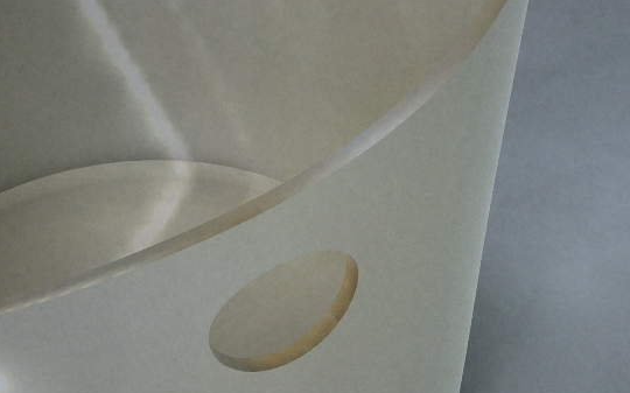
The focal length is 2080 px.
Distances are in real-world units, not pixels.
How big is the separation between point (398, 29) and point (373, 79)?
0.056ft

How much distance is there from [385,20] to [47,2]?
7.2 centimetres

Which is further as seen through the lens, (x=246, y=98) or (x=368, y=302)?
(x=246, y=98)

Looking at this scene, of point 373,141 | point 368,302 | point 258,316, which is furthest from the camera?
point 258,316

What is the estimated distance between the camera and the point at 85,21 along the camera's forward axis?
1.404 feet

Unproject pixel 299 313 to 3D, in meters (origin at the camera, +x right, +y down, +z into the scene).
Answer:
(-0.003, 0.024, 0.427)

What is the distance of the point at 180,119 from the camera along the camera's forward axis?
1.460ft

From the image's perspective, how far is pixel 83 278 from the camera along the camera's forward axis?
280 millimetres

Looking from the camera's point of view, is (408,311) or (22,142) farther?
(22,142)

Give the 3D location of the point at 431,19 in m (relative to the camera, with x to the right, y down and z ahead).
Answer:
(0.022, -0.033, 0.385)

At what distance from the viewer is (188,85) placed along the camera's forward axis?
0.439 meters

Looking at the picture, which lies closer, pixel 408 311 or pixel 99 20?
pixel 408 311

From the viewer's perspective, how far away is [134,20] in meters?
0.429

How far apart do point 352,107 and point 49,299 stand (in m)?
0.151

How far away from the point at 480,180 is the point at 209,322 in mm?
57

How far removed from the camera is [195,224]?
0.445 metres

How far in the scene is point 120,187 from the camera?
452 mm

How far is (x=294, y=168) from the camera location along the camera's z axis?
44.3cm

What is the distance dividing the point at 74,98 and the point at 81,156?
0.63 inches

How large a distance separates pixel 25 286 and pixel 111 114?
0.135ft

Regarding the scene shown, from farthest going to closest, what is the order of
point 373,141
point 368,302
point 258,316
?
point 258,316, point 368,302, point 373,141

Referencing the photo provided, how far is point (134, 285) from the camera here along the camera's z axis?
0.279 m

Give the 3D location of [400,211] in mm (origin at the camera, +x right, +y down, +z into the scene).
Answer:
(12, 2, 298)
